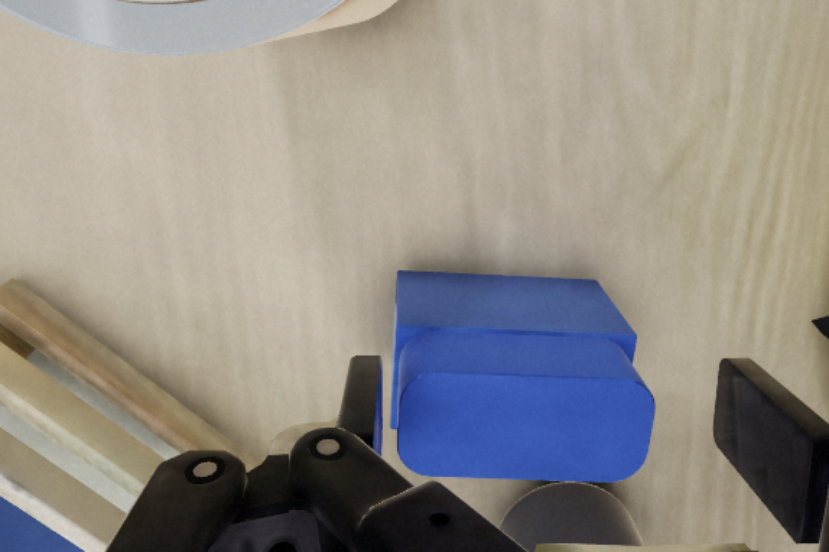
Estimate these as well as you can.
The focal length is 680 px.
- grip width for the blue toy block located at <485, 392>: 6.1 cm
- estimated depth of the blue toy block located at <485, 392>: 15.5 cm
